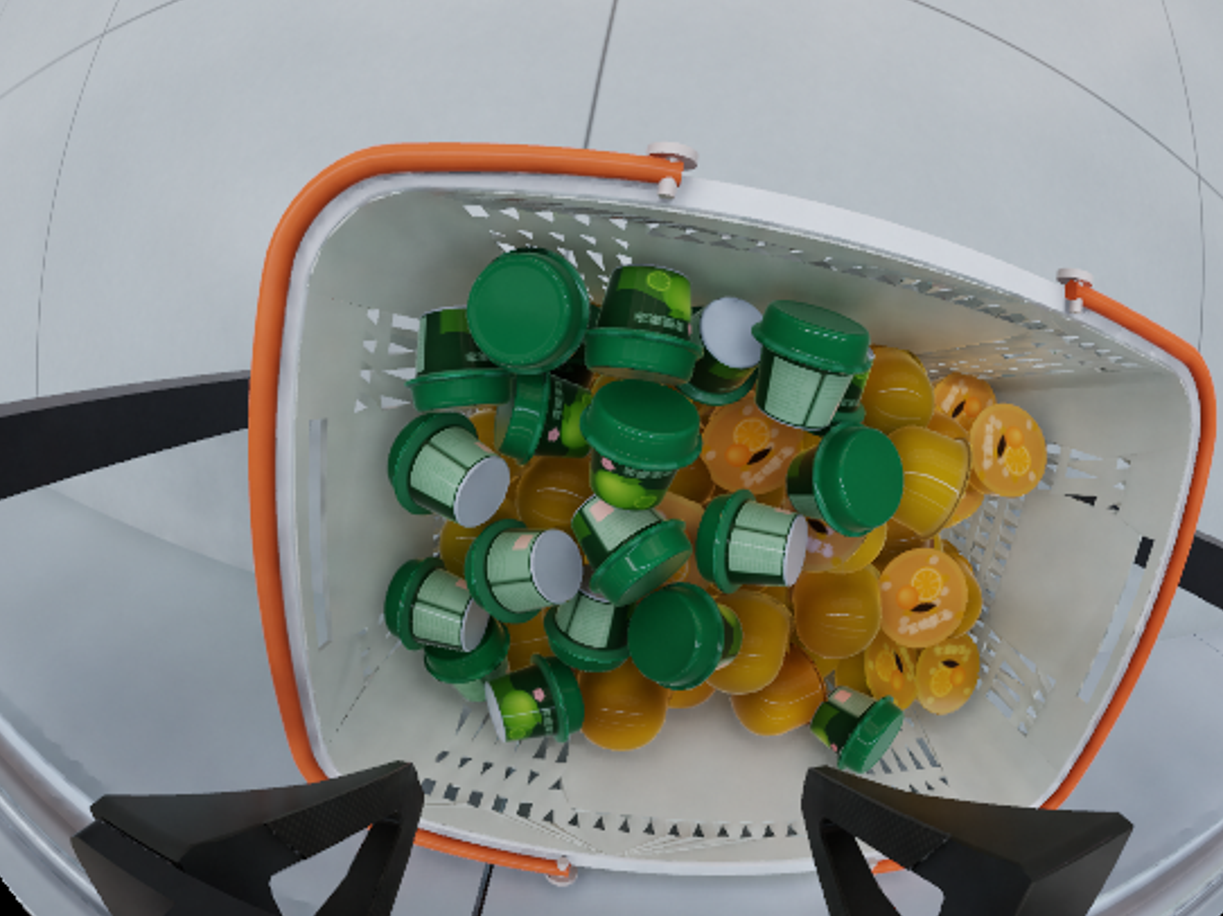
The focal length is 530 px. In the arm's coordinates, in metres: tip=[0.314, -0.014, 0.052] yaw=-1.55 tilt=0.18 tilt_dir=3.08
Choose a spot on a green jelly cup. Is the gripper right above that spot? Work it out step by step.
Green jelly cup: pixel (644, 445)
Where the gripper would land: (622, 568)
Gap right in the picture: about 0.009 m
Gap up in the picture: about 0.061 m
Picture right, in the arm's axes = (cos(yaw), sin(yaw)) = (cos(-1.55), sin(-1.55)) = (0.021, -1.000)
Picture up, in the arm's axes = (-sin(yaw), cos(yaw)) = (1.000, 0.021)
Move = gap right * picture right + gap up * picture up = 0.009 * (0.021, -1.000) + 0.061 * (1.000, 0.021) = (0.061, -0.008) m
Goal = tip + move = (0.314, -0.014) + (0.061, -0.008) = (0.375, -0.022) m
Length of the move = sqrt(0.061^2 + (-0.008)^2) = 0.062 m
Lined up (within 0.02 m)? 0.062 >= 0.02, so no
